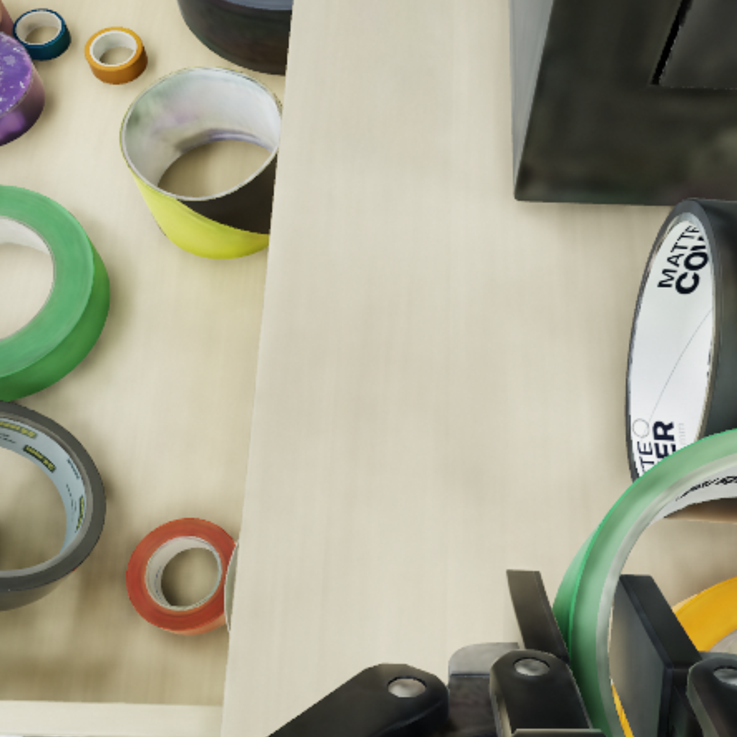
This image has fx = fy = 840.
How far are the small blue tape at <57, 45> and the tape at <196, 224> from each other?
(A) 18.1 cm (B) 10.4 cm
(A)
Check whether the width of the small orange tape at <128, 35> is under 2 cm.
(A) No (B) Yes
(A)
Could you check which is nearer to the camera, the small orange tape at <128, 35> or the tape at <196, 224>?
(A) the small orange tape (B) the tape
(B)
